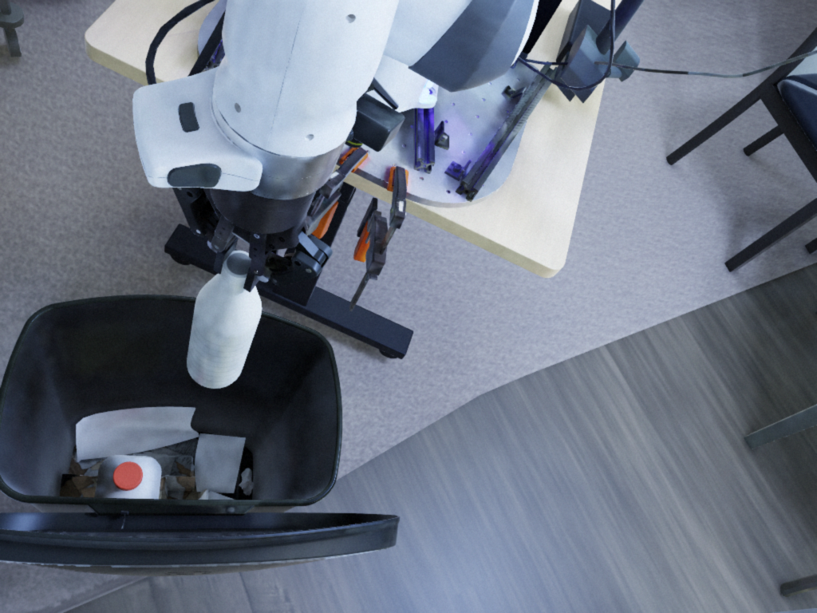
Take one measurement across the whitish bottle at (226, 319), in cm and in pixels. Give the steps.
Physical size: about 6.2 cm
Endpoints: (193, 314), (257, 324)
Size in the image = sqrt((257 - 193)^2 + (324 - 314)^2) = 65 px
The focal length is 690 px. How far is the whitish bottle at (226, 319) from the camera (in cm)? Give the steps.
Depth = focal length * physical size / size in the image = 690 * 6.2 / 65 = 65.8 cm
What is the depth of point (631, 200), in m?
2.176
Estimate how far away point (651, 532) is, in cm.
164.9
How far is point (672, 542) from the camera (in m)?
1.655
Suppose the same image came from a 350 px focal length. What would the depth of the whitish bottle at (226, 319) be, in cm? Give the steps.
Depth = focal length * physical size / size in the image = 350 * 6.2 / 65 = 33.4 cm
